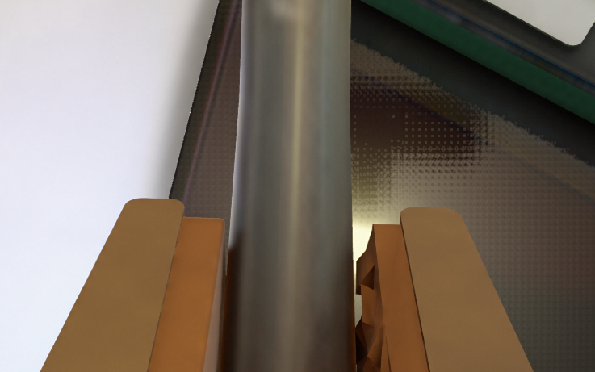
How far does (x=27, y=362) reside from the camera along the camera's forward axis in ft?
0.587

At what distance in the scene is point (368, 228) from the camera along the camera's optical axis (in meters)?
0.200

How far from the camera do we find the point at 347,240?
0.066 metres

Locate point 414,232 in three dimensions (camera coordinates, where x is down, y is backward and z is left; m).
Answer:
(0.003, -0.063, -0.008)

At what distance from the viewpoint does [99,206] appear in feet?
0.649

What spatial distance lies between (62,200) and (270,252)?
5.63 inches

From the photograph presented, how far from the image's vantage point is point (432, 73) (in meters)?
0.216

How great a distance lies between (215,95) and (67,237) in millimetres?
48

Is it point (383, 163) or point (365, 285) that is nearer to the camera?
point (365, 285)

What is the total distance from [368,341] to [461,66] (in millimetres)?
164

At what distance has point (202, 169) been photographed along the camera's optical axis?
20.4 cm

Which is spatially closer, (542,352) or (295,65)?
(295,65)

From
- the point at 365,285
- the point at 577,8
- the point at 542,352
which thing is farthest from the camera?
the point at 577,8

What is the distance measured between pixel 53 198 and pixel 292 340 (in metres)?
0.147

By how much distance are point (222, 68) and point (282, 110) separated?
15.0 centimetres

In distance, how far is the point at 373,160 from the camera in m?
0.207

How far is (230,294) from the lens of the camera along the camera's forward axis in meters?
0.065

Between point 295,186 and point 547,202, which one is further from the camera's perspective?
point 547,202

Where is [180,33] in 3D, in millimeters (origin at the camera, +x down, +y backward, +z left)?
(-37, -216, 28)

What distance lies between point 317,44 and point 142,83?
0.146m

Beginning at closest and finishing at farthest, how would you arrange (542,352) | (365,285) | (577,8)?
(365,285) → (542,352) → (577,8)

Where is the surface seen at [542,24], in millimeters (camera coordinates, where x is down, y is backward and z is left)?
(-38, -216, -58)

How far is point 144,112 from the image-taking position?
8.17 inches
